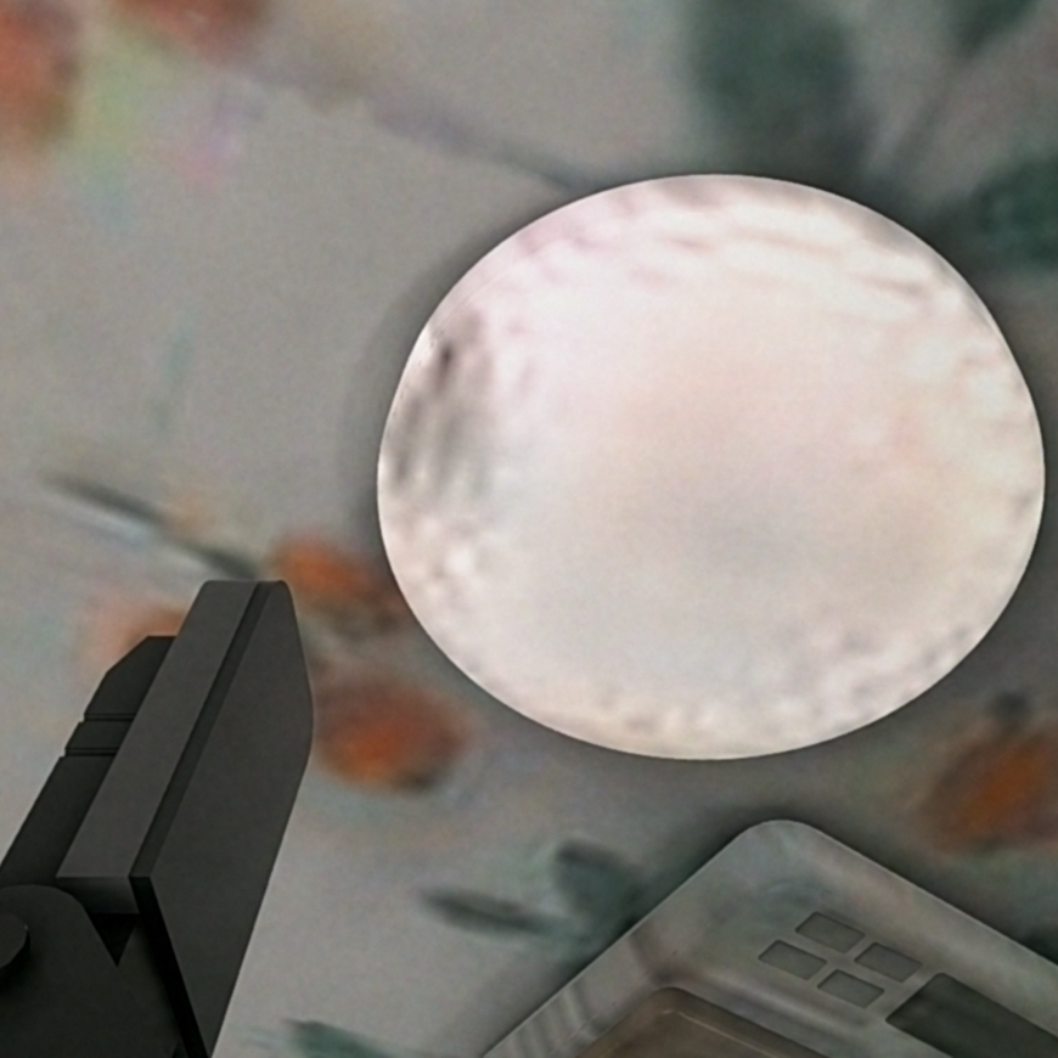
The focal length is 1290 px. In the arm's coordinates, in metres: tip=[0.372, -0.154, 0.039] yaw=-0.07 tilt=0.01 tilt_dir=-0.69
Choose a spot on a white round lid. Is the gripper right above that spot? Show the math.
White round lid: pixel (606, 511)
Going straight down, the gripper lands at: (722, 518)
Gap right in the picture ≈ -0.013 m
Gap up in the picture ≈ 0.001 m
Picture right, in the arm's axes = (cos(yaw), sin(yaw)) = (cos(-0.07), sin(-0.07)) = (0.998, -0.070)
Picture up, in the arm's axes = (-sin(yaw), cos(yaw)) = (0.070, 0.998)
Move = gap right × picture right + gap up × picture up = -0.013 × (0.998, -0.070) + 0.001 × (0.070, 0.998) = (-0.013, 0.002) m
Target = tip + move = (0.372, -0.154) + (-0.013, 0.002) = (0.359, -0.152) m
Distance to move = √((-0.013)² + 0.002²) = 0.013 m
Lined up (within 0.02 m)? 0.013 < 0.02, so yes
